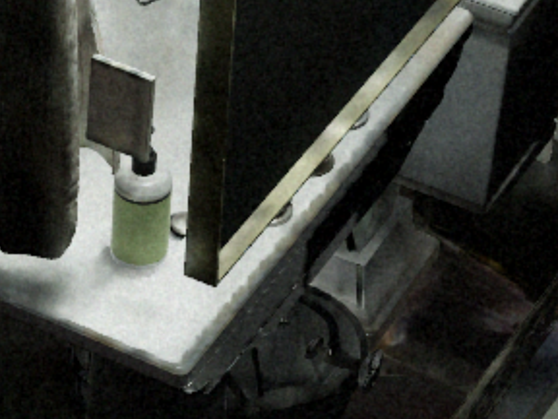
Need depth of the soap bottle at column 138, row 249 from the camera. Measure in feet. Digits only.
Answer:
14.9
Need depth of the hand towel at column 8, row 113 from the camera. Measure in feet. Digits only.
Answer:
14.4
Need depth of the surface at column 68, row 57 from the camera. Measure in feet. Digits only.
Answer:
14.1
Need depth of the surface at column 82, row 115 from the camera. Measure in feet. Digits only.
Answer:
14.5
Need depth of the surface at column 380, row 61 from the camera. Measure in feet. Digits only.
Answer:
15.3
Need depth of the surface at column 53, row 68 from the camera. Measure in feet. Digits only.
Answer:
14.1
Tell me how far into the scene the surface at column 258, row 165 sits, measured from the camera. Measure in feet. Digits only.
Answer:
14.5
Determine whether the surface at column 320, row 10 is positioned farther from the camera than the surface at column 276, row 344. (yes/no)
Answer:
No
